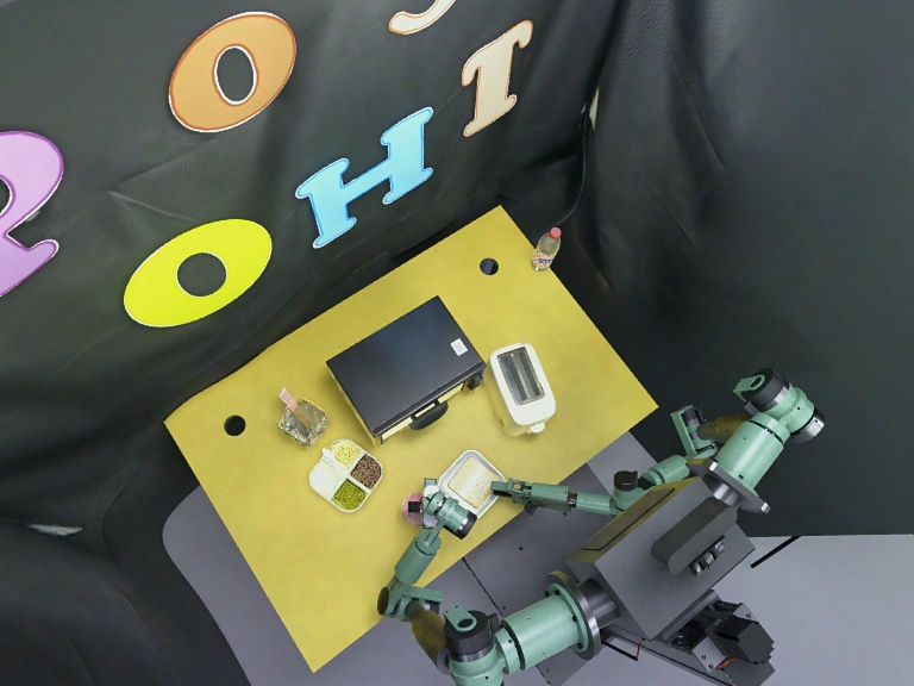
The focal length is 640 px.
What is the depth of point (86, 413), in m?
1.42
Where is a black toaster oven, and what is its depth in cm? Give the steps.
Position in the image: (398, 370)
Edges: (352, 408), (468, 338)
Span in pixels = √((468 − 352)² + (408 − 338)²) = 135 px
Real span ≈ 35.6 cm
Depth = focal length × real span ÷ span in pixels = 640 × 35.6 ÷ 135 = 168.8 cm
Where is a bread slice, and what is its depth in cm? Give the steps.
Position in the image: (479, 491)
Edges: (458, 470), (490, 495)
Span in pixels = √((490 − 458)² + (495 − 470)²) = 41 px
Real span ≈ 11.1 cm
Depth = focal length × real span ÷ span in pixels = 640 × 11.1 ÷ 41 = 173.3 cm
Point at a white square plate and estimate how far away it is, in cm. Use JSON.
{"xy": [462, 501], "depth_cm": 176.3}
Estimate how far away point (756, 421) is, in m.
1.33
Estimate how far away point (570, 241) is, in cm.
236.8
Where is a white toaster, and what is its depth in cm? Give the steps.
Position in the image: (514, 404)
Edges: (502, 348), (535, 432)
Span in pixels = √((535 − 502)² + (432 − 348)²) = 90 px
Real span ≈ 24.3 cm
Depth = focal length × real span ÷ span in pixels = 640 × 24.3 ÷ 90 = 172.8 cm
